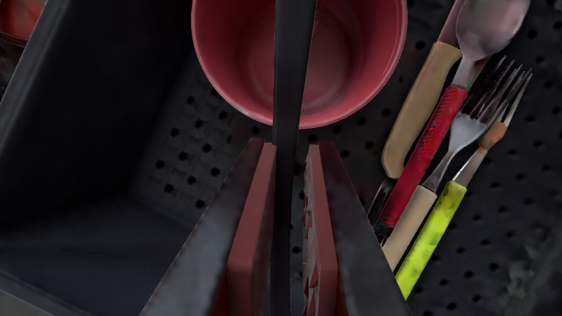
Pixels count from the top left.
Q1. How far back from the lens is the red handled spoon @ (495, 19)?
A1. 21.4 cm

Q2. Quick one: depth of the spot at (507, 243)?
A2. 22.8 cm

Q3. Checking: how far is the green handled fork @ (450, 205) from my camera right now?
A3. 21.9 cm

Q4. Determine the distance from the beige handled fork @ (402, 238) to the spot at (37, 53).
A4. 22.6 cm

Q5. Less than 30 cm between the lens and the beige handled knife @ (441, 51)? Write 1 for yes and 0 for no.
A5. 1

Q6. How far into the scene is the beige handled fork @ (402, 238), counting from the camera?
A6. 22.1 cm

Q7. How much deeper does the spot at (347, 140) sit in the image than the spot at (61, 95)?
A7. 8.3 cm

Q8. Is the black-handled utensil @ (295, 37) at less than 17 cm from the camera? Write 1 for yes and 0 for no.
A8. 1

